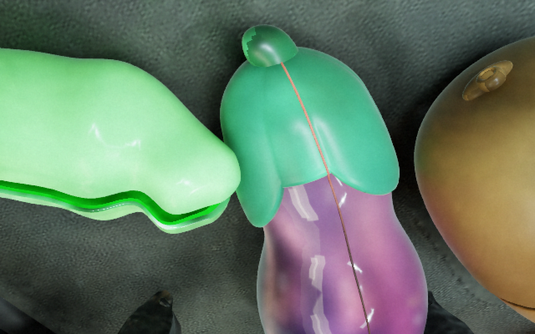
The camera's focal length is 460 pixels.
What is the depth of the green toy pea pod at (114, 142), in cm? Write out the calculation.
Actual size ≈ 2.2 cm
Edges: (105, 196), (129, 63)
Apparent size = √((129 - 105)² + (196 - 63)²) = 135 px
Distance = focal length · actual size / apparent size = 460 · 2.2 / 135 = 7.5 cm
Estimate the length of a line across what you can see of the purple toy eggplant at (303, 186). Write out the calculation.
Actual size ≈ 2.8 cm
Edges: (239, 200), (398, 167)
Apparent size = √((398 - 239)² + (200 - 167)²) = 162 px
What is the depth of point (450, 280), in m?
0.13
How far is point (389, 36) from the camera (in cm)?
9.0
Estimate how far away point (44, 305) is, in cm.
13.2
